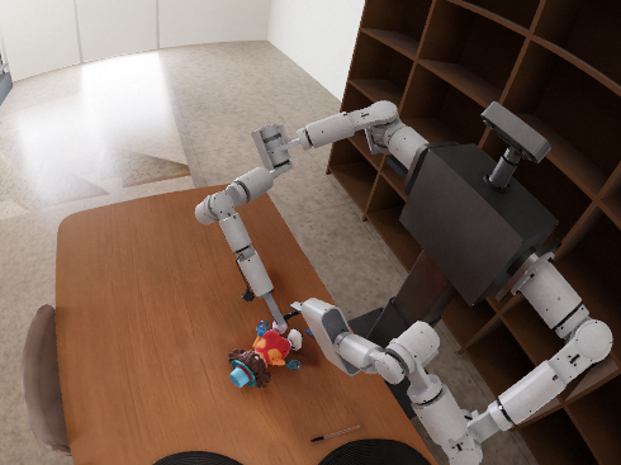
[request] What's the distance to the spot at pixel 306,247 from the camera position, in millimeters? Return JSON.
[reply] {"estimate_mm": 2351}
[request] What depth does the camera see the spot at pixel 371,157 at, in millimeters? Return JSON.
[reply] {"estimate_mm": 2357}
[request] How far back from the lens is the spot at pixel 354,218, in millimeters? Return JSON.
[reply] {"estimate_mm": 2626}
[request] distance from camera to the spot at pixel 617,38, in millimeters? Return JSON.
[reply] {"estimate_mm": 927}
